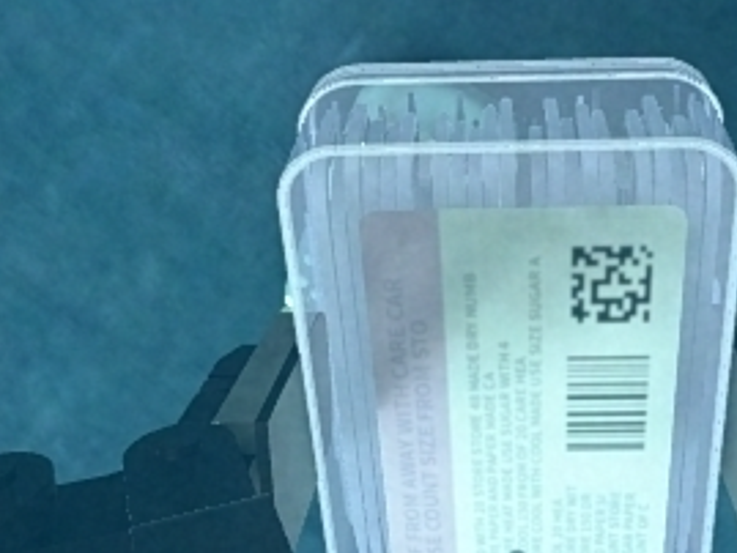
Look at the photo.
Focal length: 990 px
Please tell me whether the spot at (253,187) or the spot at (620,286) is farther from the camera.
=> the spot at (253,187)
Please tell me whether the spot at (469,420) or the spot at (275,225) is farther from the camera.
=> the spot at (275,225)
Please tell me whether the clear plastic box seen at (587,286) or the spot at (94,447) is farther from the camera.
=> the spot at (94,447)
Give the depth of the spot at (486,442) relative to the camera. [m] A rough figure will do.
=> around 0.14 m
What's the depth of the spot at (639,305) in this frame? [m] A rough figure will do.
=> around 0.13 m
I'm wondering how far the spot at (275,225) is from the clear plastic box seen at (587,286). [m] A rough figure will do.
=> around 0.13 m
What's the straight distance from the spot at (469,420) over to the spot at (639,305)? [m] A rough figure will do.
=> around 0.03 m
